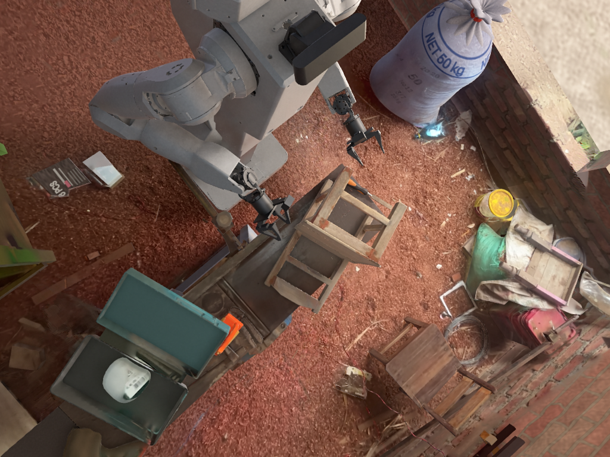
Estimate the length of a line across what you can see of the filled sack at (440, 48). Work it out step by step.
Actual size ≈ 43.6 cm
Opposite edges: (415, 23), (474, 80)
Size in the image = √((474 - 415)² + (80 - 23)²) = 82 px
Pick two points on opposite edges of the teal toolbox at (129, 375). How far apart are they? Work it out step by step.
Actual size ≈ 51.2 cm
Opposite edges: (101, 419), (180, 296)
Size in the image = √((180 - 101)² + (419 - 296)²) = 146 px
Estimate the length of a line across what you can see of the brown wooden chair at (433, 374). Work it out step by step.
Actual size ≈ 59.1 cm
Opposite edges: (396, 335), (472, 415)
Size in the image = √((472 - 396)² + (415 - 335)²) = 110 px
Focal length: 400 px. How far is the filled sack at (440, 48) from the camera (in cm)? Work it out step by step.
Depth = focal length · actual size / size in the image = 400 · 43.6 / 82 = 212.7 cm
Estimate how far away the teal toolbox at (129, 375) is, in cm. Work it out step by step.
Depth = focal length · actual size / size in the image = 400 · 51.2 / 146 = 140.3 cm
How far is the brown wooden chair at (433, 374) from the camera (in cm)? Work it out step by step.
Depth = focal length · actual size / size in the image = 400 · 59.1 / 110 = 214.9 cm
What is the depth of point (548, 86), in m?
2.261
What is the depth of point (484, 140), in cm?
274.2
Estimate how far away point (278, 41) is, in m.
0.821
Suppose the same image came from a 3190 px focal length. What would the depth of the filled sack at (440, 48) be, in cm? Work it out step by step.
Depth = focal length · actual size / size in the image = 3190 · 43.6 / 82 = 1696.1 cm
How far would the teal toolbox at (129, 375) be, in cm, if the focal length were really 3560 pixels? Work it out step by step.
Depth = focal length · actual size / size in the image = 3560 · 51.2 / 146 = 1248.4 cm
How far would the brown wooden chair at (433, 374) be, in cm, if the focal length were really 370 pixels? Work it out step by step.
Depth = focal length · actual size / size in the image = 370 · 59.1 / 110 = 198.8 cm
